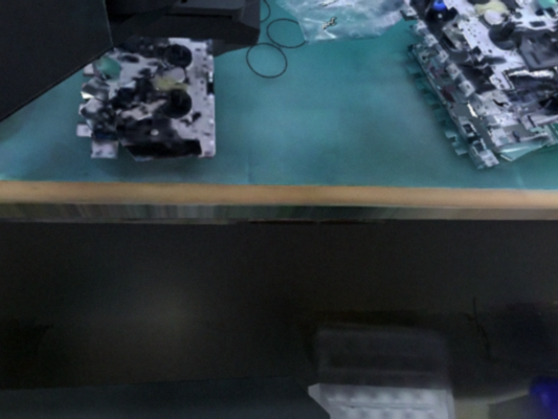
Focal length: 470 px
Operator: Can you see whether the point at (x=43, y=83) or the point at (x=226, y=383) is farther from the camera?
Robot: the point at (x=226, y=383)
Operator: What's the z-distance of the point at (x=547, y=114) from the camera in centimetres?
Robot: 36.4cm
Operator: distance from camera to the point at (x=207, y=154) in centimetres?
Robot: 31.3cm
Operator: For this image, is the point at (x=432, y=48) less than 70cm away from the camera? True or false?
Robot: true
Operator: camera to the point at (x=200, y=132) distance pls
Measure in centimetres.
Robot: 31.9cm
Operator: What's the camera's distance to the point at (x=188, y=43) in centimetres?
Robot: 34.7cm
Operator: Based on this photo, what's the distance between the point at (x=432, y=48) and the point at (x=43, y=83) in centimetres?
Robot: 30.6cm
